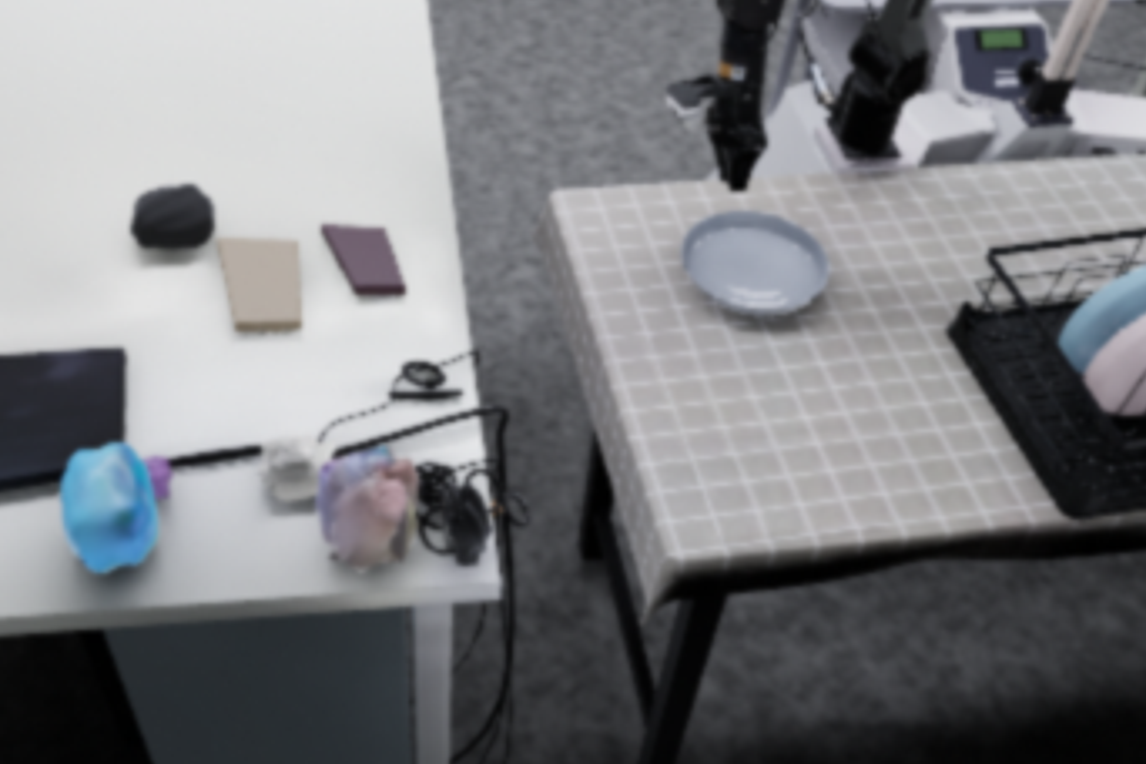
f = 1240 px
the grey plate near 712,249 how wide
0.18 meters
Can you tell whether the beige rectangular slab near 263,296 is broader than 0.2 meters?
no
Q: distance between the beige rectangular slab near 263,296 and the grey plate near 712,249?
0.56 meters
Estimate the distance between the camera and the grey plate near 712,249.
1.58 meters
